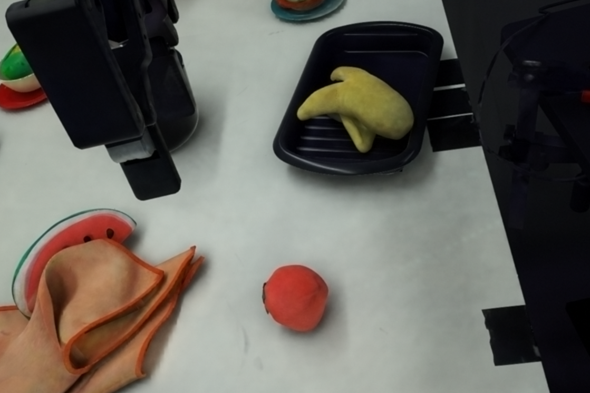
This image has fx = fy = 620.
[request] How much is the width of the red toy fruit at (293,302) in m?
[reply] 0.054
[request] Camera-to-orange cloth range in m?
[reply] 0.530
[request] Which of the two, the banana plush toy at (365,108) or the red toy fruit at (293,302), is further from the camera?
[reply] banana plush toy
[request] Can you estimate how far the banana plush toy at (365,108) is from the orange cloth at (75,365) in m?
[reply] 0.357
